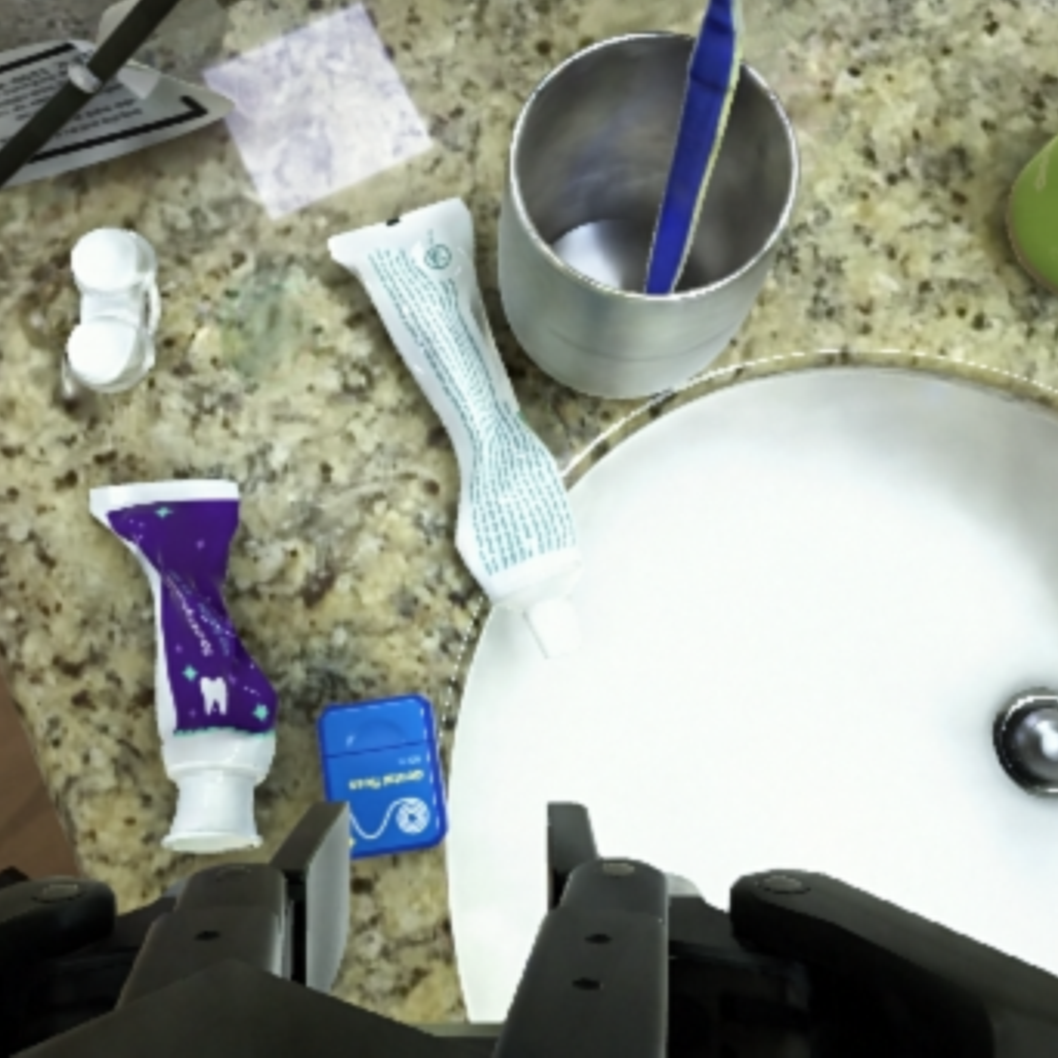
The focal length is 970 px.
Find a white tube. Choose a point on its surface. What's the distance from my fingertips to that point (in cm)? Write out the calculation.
Where the fingertips would meet: at (449, 863), depth ≈ 16.1 cm
White tube: at (518, 487), depth ≈ 32.8 cm
Forward = object depth - fingertip depth = 32.8 - 16.1 = 16.7 cm
Right of the fingertips ≈ 1.4 cm
Down from the fingertips ≈ -6.5 cm
Straight-line distance = sqrt(forward^2 + right^2 + down^2) = sqrt(16.7^2 + 1.4^2 + (-6.5)^2) = 18.0 cm
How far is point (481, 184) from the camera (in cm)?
37.9
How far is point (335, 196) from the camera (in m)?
0.379
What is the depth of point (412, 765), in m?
0.327
